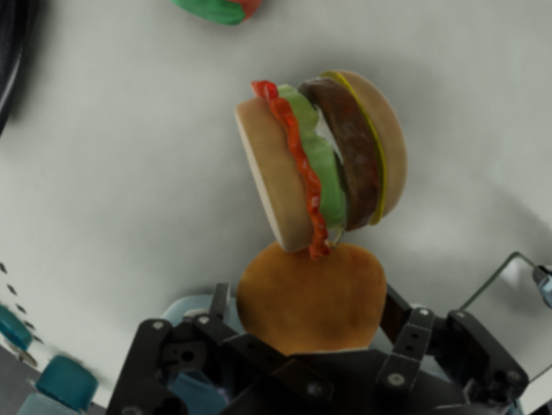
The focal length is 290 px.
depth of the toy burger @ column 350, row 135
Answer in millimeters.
90 mm
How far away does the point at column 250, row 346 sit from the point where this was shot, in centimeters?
8.7 cm
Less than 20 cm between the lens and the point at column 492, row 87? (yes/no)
Yes
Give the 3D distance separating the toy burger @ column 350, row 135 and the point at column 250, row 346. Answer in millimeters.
76 mm
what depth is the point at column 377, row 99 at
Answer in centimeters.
9.3 cm
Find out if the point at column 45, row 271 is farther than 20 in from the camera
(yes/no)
No
